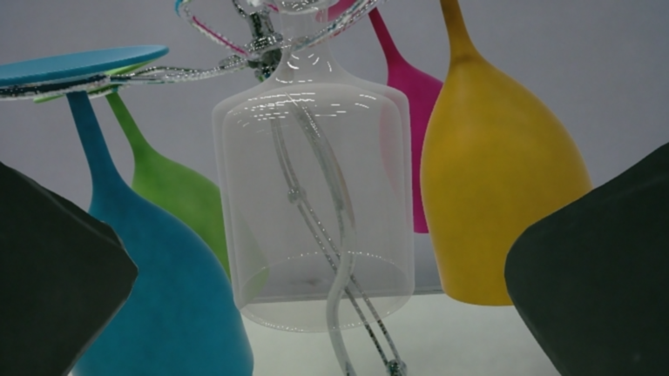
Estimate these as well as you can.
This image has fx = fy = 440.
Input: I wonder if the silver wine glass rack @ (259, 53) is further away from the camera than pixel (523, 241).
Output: Yes
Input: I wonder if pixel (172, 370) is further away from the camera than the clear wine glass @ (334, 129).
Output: Yes
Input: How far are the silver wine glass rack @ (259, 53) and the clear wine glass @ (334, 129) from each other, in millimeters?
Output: My estimate is 109mm.
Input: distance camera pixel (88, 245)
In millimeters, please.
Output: Around 80mm.
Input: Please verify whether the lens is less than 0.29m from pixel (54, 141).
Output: No
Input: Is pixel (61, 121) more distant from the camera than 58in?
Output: No
